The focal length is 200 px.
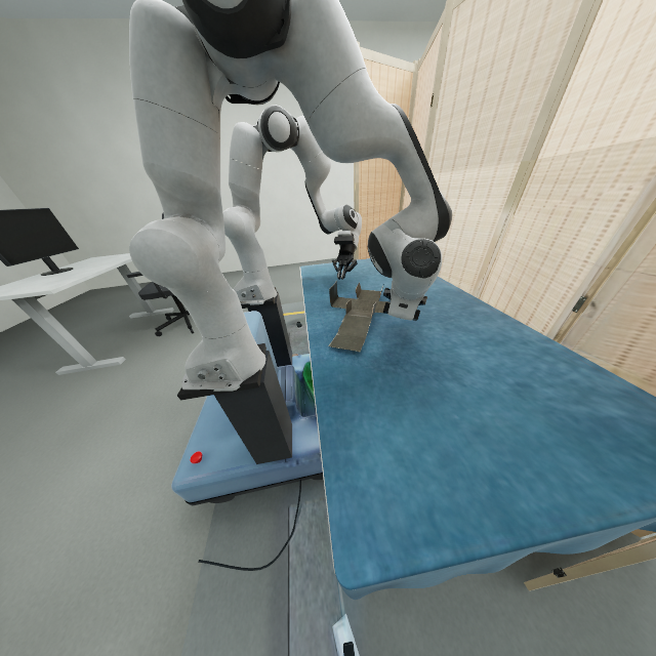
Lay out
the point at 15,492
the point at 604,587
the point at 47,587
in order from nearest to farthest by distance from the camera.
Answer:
the point at 604,587 → the point at 47,587 → the point at 15,492

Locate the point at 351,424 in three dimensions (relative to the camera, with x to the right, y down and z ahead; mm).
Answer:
(50, 208, 428)

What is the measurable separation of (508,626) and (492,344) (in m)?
0.863

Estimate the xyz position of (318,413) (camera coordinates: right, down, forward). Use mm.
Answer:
(-22, 196, 456)

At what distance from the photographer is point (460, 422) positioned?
1.357ft

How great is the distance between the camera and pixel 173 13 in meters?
0.244

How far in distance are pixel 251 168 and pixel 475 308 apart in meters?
0.971

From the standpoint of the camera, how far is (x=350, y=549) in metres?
0.278

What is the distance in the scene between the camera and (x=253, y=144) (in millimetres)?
659

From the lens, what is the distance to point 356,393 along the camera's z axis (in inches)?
19.46

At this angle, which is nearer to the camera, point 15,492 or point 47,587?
point 47,587

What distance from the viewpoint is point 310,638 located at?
0.617m

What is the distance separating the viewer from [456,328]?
0.681 metres

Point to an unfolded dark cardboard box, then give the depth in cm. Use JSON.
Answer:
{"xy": [355, 316], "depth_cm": 75.5}

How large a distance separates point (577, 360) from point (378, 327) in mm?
522

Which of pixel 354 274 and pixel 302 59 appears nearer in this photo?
pixel 302 59

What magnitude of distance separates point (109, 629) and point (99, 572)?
0.195m

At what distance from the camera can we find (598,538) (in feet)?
1.016
